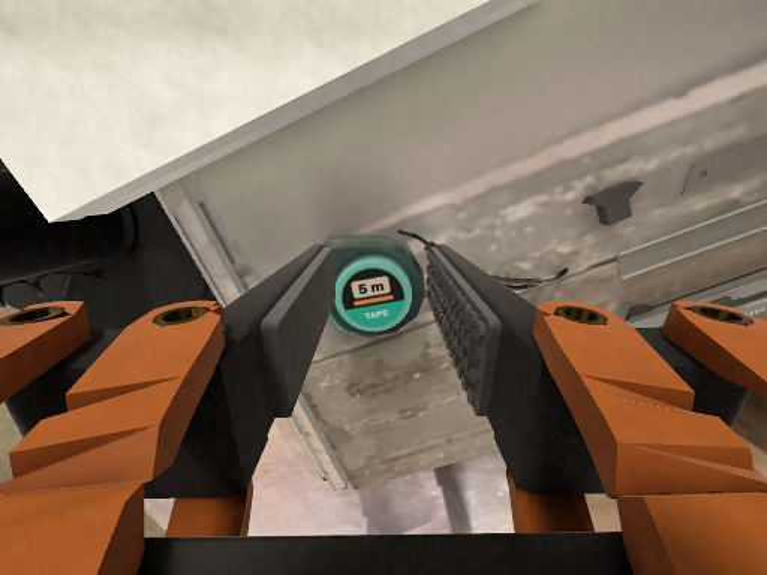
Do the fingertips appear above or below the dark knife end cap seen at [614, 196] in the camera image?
In the camera image, the fingertips are below the dark knife end cap seen at [614, 196].
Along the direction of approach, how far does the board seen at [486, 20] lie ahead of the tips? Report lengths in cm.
Roughly 9.3cm.
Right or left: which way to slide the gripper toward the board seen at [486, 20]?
Pretty sure it's right.
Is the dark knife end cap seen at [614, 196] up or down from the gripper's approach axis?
For pointing at the dark knife end cap seen at [614, 196], the required vertical shift in gripper coordinates is up.
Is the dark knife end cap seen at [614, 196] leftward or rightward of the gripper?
right
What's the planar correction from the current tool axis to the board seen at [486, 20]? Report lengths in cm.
Move 5.8cm to the right and 11.6cm up.
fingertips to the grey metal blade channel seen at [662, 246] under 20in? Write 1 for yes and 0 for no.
1
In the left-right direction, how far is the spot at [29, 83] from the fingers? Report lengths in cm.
Maybe 17.3cm to the left.
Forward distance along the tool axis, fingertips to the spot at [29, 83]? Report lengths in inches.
Something like 2.7in.
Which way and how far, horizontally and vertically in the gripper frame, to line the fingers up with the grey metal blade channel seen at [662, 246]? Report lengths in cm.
The gripper should go 20.1cm to the right and 1.1cm down.
